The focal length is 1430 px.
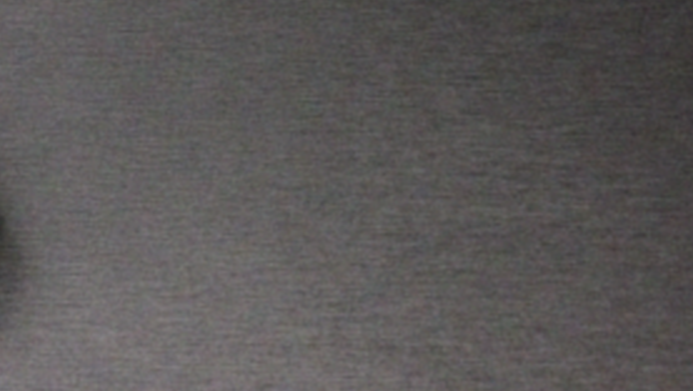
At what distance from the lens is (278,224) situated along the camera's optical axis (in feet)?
1.456

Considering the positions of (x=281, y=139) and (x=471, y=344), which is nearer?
(x=471, y=344)

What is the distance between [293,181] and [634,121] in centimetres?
11.0

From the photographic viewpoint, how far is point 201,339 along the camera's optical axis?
426mm

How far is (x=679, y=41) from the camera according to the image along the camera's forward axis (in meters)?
0.473

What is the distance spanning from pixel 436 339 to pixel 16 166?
144mm

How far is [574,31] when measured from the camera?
0.475 meters

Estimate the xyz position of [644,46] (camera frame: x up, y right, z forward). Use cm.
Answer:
(4.9, 9.8, 47.2)

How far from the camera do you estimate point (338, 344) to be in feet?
1.395

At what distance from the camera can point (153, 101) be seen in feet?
1.525

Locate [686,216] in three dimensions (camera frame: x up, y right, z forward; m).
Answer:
(-0.007, 0.104, 0.443)

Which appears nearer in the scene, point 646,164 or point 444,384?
point 444,384

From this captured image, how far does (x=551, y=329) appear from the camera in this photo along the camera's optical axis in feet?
1.399

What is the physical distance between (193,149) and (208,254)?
38 mm

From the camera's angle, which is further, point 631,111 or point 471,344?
point 631,111

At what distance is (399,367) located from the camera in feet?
1.383

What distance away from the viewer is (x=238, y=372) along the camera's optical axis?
422 millimetres

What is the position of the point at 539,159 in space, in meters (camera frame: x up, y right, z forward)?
(0.011, 0.061, 0.453)

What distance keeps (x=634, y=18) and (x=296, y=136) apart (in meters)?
0.120

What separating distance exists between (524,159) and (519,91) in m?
0.025
